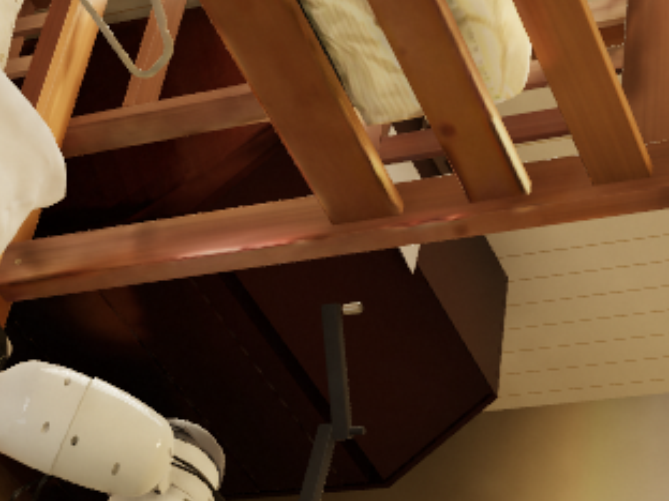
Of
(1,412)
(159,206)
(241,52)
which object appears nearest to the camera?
(1,412)

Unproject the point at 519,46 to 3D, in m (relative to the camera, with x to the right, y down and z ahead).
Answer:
(0.206, -0.228, 2.116)

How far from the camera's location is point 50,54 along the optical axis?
2781 mm

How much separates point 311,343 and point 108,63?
25.48 inches

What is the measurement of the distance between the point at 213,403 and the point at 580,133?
170.6 cm

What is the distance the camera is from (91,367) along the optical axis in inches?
143.72

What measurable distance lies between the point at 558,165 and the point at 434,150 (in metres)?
0.177

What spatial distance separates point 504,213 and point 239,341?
4.499 ft

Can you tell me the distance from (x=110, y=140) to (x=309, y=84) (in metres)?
0.689

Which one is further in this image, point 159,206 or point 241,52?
point 159,206

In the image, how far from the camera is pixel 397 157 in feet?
7.732

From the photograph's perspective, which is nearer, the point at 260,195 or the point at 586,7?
the point at 586,7

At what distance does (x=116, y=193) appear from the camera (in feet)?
10.830

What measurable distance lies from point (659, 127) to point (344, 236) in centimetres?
39.4

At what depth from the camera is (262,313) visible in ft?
11.525

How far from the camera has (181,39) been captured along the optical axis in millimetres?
3487

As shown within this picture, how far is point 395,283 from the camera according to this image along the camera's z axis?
3.572m

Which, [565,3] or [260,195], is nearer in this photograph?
[565,3]

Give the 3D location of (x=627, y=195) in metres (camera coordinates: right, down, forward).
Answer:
(0.331, -0.062, 2.169)

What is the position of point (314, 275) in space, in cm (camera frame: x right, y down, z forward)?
(-3.7, 4.5, 344.6)

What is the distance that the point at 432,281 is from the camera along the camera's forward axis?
143.09 inches

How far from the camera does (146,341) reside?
139.74 inches

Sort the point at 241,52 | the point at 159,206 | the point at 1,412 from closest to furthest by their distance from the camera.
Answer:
the point at 1,412
the point at 241,52
the point at 159,206
